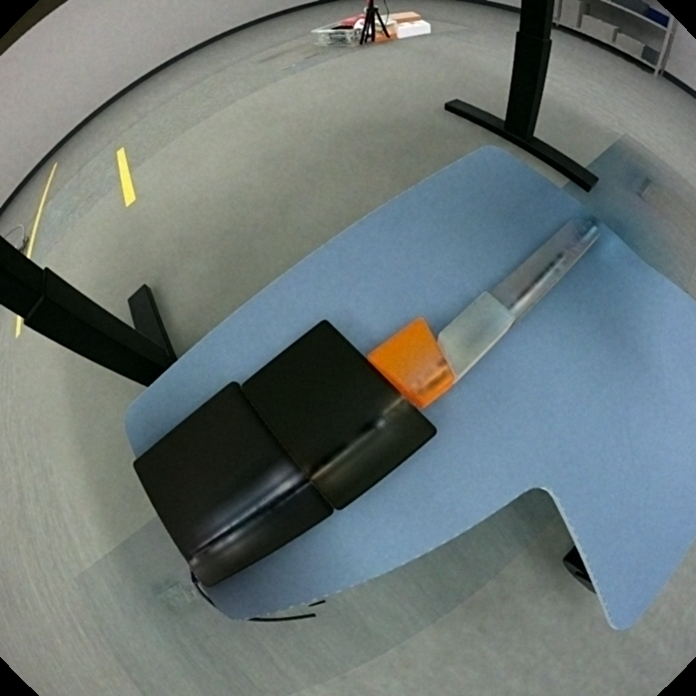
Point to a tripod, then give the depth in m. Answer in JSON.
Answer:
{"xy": [372, 9], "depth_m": 1.009}

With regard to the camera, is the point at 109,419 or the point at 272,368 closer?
the point at 272,368

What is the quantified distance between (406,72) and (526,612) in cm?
180.5

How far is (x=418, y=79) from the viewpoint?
0.989 m

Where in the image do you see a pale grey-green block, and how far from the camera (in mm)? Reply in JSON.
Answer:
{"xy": [488, 329], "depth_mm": 323}

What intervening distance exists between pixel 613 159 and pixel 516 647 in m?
1.355

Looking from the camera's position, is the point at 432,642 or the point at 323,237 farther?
the point at 323,237

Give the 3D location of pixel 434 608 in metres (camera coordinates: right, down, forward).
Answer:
(0.140, 0.421, 0.384)

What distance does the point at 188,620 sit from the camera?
0.416m

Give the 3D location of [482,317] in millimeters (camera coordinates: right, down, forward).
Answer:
(147, -33, 329)

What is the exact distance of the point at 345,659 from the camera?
1.194ft

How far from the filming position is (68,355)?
2.378 ft

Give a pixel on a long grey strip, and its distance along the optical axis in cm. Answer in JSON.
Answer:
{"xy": [517, 300], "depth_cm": 34.4}

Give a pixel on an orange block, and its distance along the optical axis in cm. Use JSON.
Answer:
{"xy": [426, 363], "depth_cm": 32.3}

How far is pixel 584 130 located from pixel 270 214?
1.160m

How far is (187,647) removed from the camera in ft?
1.277

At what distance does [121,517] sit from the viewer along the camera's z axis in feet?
1.693

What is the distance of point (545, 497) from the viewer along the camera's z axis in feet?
1.382

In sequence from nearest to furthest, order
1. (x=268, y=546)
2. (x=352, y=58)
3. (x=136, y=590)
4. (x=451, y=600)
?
(x=268, y=546), (x=451, y=600), (x=136, y=590), (x=352, y=58)

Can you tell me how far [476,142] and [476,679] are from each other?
1.276m

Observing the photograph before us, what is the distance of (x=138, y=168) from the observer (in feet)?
3.583
